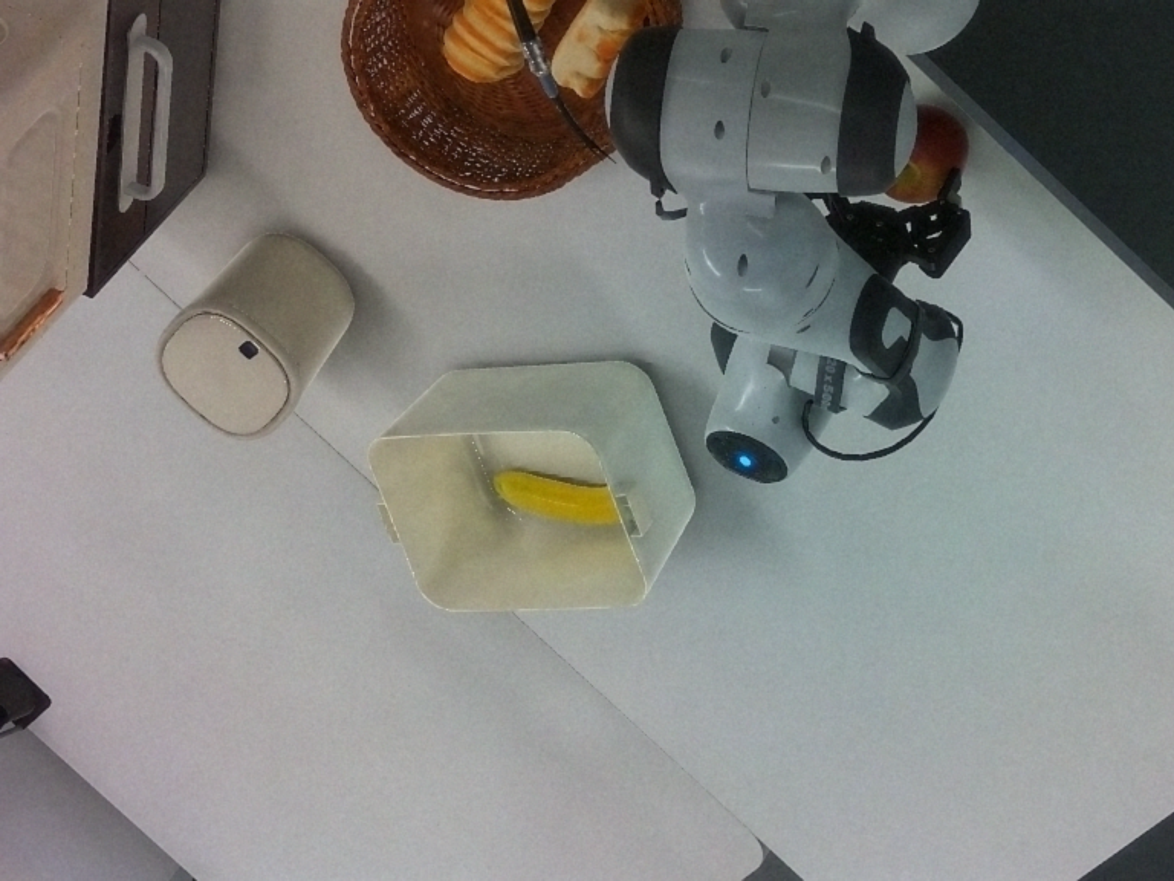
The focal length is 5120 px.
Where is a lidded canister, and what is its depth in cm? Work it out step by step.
Position in the image: (265, 306)
Edge pixels: (188, 409), (332, 265)
Size in pixels = √((332 − 188)² + (409 − 265)²) = 204 px
Real size ≈ 18.3 cm
Distance from the camera = focal length × real size ÷ size in pixels = 5120 × 18.3 ÷ 204 = 459.3 cm
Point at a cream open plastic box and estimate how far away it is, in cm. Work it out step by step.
Position in the image: (555, 439)
Edge pixels: (380, 497), (689, 480)
Size in pixels = √((689 − 380)² + (497 − 480)²) = 309 px
Real size ≈ 27.7 cm
Distance from the camera = focal length × real size ÷ size in pixels = 5120 × 27.7 ÷ 309 = 459.0 cm
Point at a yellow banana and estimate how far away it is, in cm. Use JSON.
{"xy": [522, 487], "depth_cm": 463.9}
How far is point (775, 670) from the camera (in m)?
4.68
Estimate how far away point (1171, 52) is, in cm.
506.0
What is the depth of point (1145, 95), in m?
5.10
